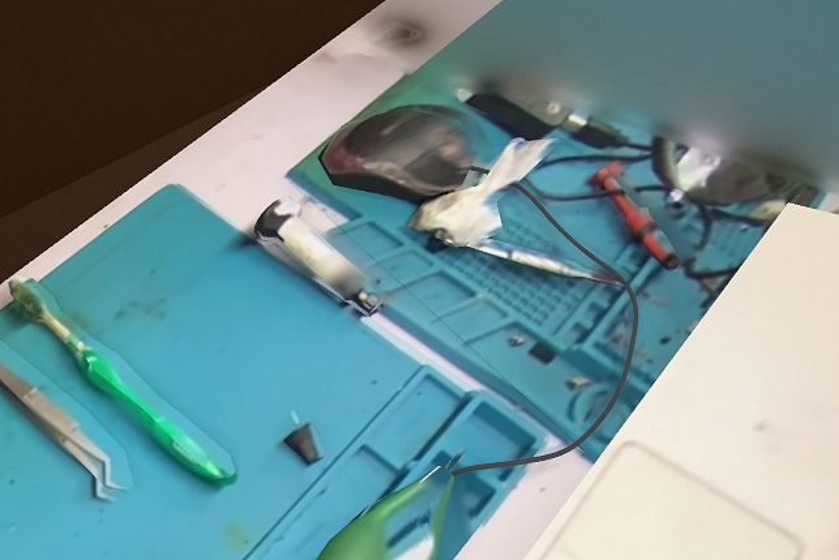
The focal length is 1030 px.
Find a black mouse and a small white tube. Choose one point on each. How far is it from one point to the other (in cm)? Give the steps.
Black mouse: pixel (362, 159), depth ≈ 68.9 cm
Small white tube: pixel (330, 269), depth ≈ 65.1 cm
Difference across the image ≈ 7.4 cm
Depth difference = 68.9 − 65.1 = 3.8 cm
Straight-line distance = √(difference across the image² + depth difference²) = √(7.4² + 3.8²) = 8.3 cm
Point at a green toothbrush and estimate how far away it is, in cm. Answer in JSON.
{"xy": [202, 445], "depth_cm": 57.5}
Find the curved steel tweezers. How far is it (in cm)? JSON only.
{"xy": [60, 423], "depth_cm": 57.8}
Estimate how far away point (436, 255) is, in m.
0.686
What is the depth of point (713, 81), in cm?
82.5
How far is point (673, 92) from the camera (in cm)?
81.2
